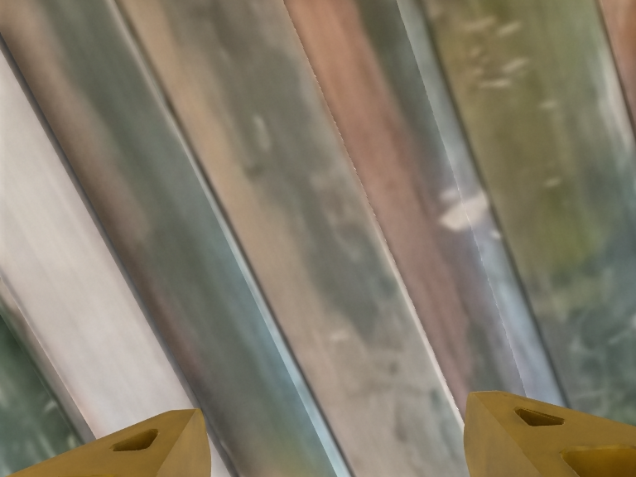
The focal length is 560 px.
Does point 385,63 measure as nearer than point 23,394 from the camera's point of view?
Yes

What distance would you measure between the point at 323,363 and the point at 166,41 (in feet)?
0.42

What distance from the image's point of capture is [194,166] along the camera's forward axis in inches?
7.90

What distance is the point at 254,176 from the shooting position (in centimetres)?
19.6

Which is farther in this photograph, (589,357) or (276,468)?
(276,468)

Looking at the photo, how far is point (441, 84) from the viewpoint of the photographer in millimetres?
186

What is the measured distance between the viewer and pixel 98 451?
0.08 meters

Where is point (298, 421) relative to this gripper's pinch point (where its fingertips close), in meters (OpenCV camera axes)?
(-0.011, 0.043, 0.133)

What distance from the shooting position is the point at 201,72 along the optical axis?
0.19 m

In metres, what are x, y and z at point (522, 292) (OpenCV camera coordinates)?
(0.075, 0.020, 0.203)

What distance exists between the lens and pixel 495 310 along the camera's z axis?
0.21 metres

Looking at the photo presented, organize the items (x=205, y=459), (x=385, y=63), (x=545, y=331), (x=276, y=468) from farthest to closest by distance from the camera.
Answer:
1. (x=276, y=468)
2. (x=545, y=331)
3. (x=385, y=63)
4. (x=205, y=459)

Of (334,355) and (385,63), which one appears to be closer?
(385,63)

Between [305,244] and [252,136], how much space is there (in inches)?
1.68

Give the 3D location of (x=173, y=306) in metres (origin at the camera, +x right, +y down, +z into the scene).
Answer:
(-0.055, 0.026, 0.212)

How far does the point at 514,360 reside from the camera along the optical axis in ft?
0.70

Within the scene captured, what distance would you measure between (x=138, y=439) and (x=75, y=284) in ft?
0.44

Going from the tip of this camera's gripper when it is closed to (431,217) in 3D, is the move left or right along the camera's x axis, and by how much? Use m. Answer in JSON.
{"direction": "right", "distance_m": 0.038}

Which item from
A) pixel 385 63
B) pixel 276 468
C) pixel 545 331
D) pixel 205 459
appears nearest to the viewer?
pixel 205 459

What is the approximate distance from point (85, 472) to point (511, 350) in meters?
0.18

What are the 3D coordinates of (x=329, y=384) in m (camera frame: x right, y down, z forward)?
(0.004, 0.057, 0.217)

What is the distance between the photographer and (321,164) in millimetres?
194

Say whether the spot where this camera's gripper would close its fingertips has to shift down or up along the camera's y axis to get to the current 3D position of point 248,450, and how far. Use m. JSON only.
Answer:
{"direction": "down", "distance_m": 0.055}

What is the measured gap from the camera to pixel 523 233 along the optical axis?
0.20m

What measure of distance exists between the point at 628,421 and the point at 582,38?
143mm

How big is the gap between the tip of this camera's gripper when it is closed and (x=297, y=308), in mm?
116

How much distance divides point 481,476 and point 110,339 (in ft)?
0.51
